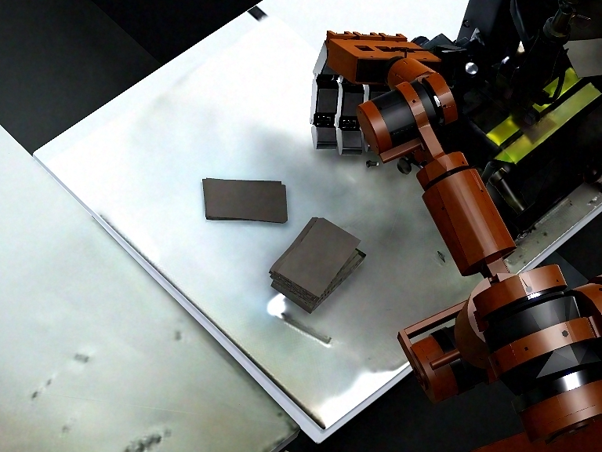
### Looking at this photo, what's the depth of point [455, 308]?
7.7 ft

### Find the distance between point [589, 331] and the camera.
6.5 ft

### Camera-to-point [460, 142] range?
8.9 ft

